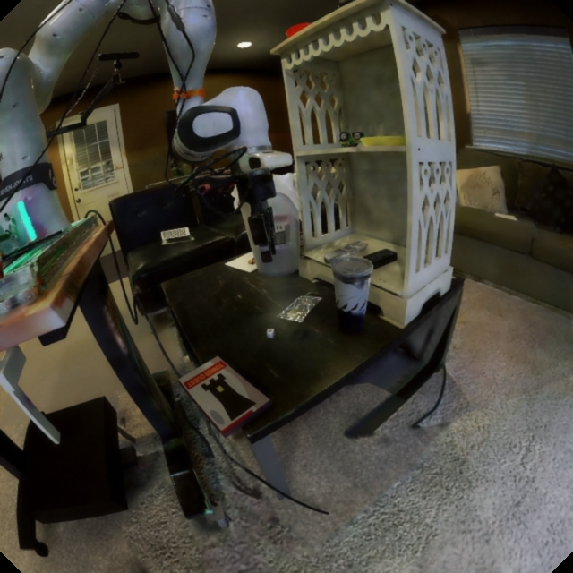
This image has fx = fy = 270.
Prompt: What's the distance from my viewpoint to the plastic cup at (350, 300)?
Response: 544 millimetres

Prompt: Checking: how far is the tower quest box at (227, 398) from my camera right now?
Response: 448 millimetres

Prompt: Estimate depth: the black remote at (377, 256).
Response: 699 millimetres

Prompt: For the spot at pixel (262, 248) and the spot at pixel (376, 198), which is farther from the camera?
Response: The spot at pixel (376, 198)

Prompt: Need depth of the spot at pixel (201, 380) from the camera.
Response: 493 millimetres

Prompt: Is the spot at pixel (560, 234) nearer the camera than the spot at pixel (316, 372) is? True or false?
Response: False

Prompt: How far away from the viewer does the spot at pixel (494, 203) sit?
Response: 1453 millimetres

